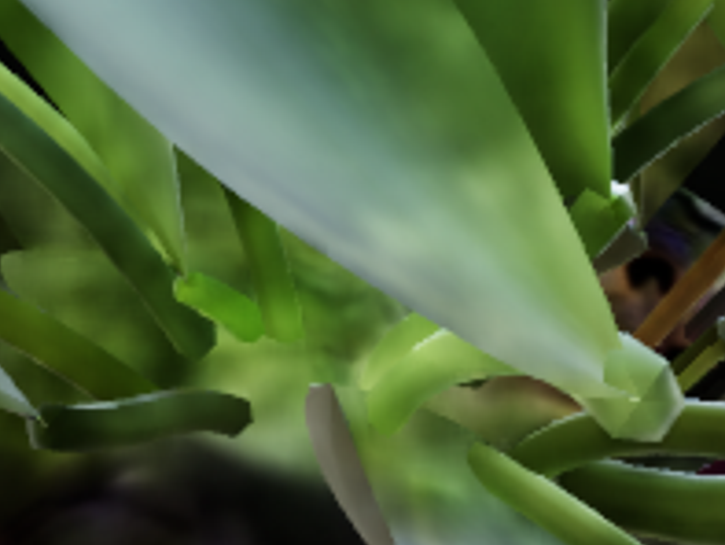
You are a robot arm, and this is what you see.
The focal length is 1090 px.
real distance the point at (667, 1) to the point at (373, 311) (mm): 41
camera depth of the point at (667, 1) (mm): 67
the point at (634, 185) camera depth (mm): 85
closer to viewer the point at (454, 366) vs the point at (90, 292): point at (454, 366)
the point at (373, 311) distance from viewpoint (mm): 98
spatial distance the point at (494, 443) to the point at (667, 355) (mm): 19
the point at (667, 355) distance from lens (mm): 96
